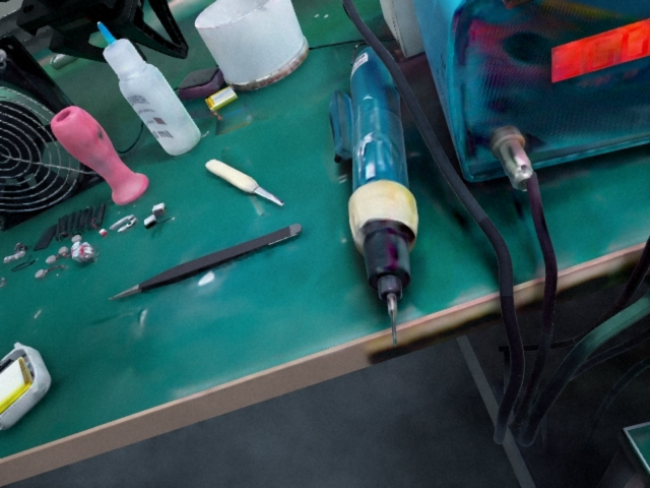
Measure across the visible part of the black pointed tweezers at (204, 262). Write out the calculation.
Physical span: about 13.1 cm
Edges: (113, 299), (300, 224)
Span in pixels = sqrt((300 - 113)^2 + (299 - 224)^2) = 201 px
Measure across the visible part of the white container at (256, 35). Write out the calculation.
Physical span: about 8.4 cm
Edges: (213, 57), (296, 16)
Span in pixels = sqrt((296 - 213)^2 + (57 - 16)^2) = 93 px
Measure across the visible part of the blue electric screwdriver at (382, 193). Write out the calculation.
Physical span: about 3.0 cm
Edges: (349, 198), (409, 190)
Span in pixels = sqrt((409 - 349)^2 + (198 - 190)^2) = 61 px
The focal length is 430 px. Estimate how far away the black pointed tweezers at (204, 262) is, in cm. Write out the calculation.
Depth = focal length * physical span / span in pixels = 430 * 13.1 / 201 = 28.0 cm
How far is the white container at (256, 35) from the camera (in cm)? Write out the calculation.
Depth = focal length * physical span / span in pixels = 430 * 8.4 / 93 = 38.8 cm
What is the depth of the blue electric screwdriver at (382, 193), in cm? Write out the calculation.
Depth = focal length * physical span / span in pixels = 430 * 3.0 / 61 = 21.1 cm
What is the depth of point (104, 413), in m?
0.23
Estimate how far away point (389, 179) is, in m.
0.22
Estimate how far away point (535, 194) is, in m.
0.18
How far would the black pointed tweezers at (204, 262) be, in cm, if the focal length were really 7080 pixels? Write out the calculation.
Depth = focal length * physical span / span in pixels = 7080 * 13.1 / 201 = 461.4 cm
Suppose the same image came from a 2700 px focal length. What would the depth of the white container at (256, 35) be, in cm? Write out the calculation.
Depth = focal length * physical span / span in pixels = 2700 * 8.4 / 93 = 243.9 cm
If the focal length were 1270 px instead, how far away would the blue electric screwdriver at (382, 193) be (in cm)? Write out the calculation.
Depth = focal length * physical span / span in pixels = 1270 * 3.0 / 61 = 62.5 cm
